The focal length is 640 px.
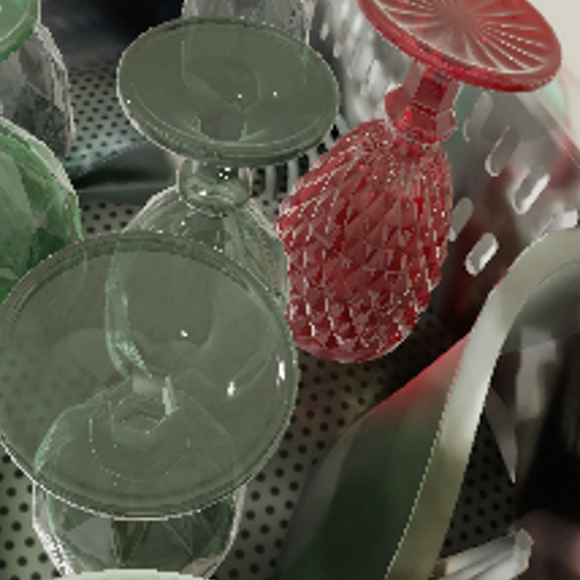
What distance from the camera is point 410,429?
20.8 cm

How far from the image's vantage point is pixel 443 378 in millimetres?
207

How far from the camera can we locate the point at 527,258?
0.647 ft

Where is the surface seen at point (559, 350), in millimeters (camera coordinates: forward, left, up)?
(266, -120, -26)

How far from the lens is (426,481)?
0.164 metres

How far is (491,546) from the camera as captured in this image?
0.207 meters

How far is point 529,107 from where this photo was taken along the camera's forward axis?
245 millimetres

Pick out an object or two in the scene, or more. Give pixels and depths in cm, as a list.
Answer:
- red goblet (462, 20): 19.4 cm
- grey-green goblet (218, 117): 16.7 cm

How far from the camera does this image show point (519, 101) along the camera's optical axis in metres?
0.249

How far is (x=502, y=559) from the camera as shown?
197 mm
